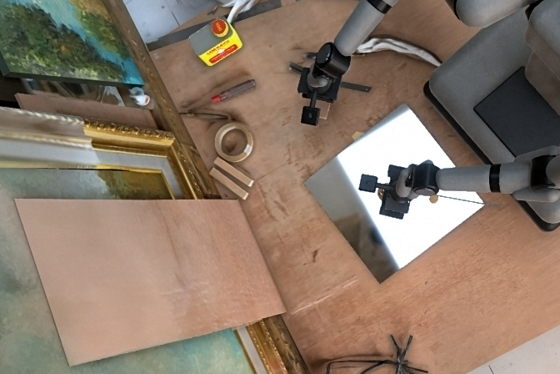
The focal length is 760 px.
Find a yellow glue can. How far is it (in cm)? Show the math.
Position in the image: (230, 42)
Edges: (195, 54), (234, 30)
Apparent span = sqrt((234 - 195)^2 + (54 - 30)^2) = 46 px
Physical span: about 12.0 cm
Distance from the camera = focal length * physical span / apparent span = 760 * 12.0 / 46 = 198.3 cm
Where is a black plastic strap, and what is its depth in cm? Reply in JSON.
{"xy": [404, 369], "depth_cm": 199.3}
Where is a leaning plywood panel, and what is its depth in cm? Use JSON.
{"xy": [177, 290], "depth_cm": 171.9}
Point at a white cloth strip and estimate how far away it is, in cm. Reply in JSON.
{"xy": [413, 51], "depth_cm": 198.0}
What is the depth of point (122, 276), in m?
1.594
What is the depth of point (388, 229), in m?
2.009
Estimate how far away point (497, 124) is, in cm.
176.5
